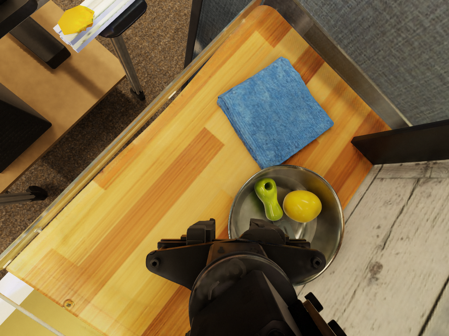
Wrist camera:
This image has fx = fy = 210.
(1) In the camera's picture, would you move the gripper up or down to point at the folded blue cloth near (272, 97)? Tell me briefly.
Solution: Shift up.
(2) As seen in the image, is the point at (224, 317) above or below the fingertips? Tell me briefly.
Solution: In the image, the point at (224, 317) is below the fingertips.
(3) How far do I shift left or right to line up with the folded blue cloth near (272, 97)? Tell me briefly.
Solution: About 49 mm right.
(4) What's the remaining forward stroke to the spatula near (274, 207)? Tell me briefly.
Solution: The spatula near (274, 207): 34 mm.
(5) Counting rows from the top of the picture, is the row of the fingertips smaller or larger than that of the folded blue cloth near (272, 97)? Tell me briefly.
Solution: The row number is larger for the fingertips.
